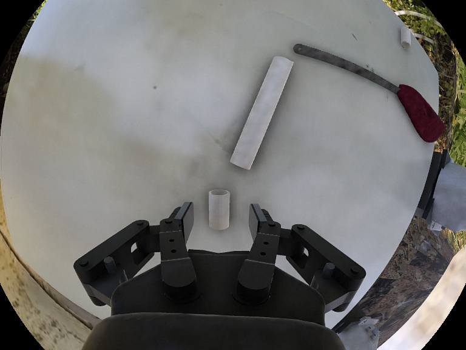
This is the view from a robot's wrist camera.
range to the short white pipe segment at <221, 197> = 15.4 cm
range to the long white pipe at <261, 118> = 14.1 cm
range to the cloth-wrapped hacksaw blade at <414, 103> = 14.7 cm
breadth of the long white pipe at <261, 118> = 1.8 cm
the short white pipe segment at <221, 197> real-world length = 3.8 cm
